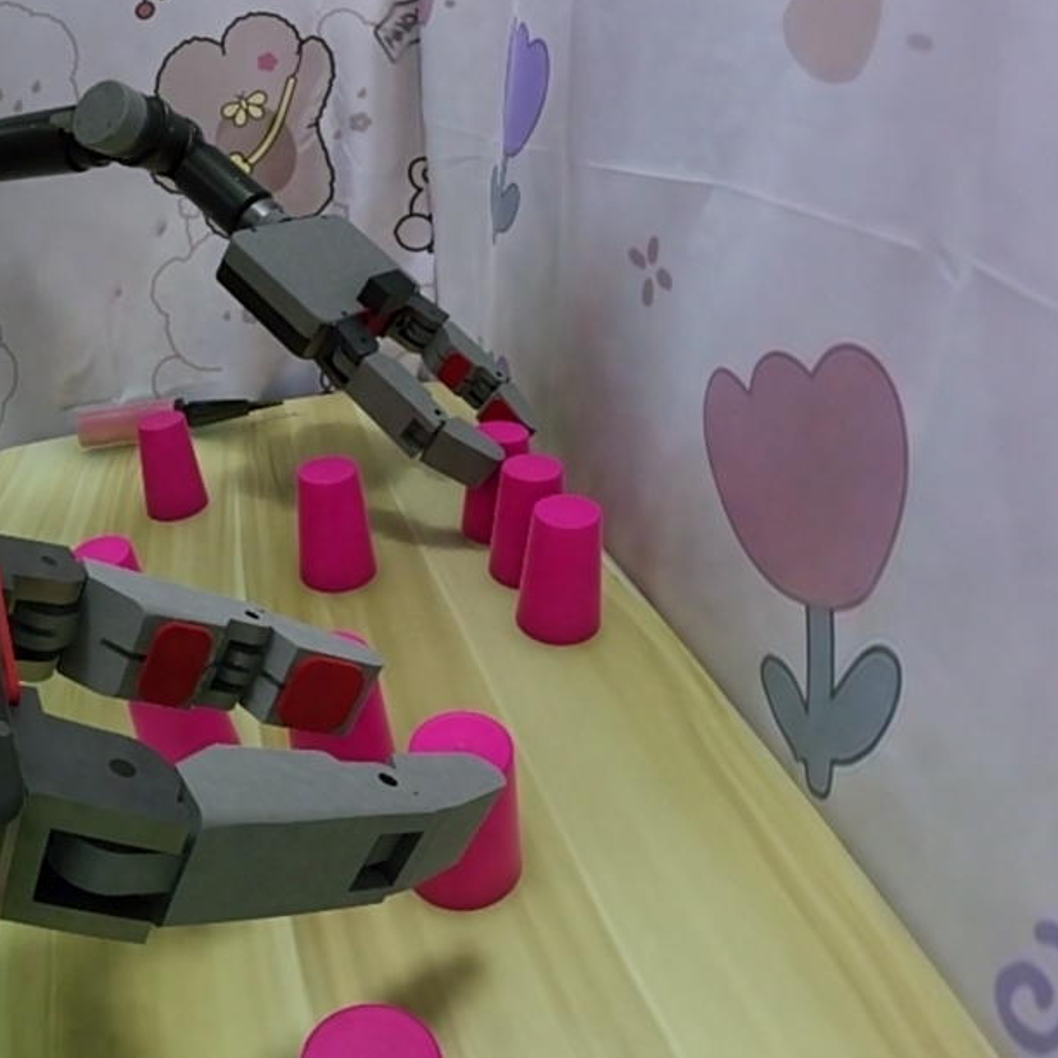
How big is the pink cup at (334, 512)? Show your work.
True size ~ 9.8 cm
Opposite edges: (332, 456), (339, 592)
Size in the image = sqrt((339 - 332)**2 + (592 - 456)**2) = 136 px
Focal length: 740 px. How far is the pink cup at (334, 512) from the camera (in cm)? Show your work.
Distance = focal length * true size / size in the image = 740 * 9.8 / 136 = 53.3 cm
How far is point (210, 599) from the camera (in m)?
0.251
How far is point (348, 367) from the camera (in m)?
0.517
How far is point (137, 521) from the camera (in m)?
0.613
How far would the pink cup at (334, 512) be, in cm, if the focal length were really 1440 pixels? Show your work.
Distance = focal length * true size / size in the image = 1440 * 9.8 / 136 = 103.8 cm
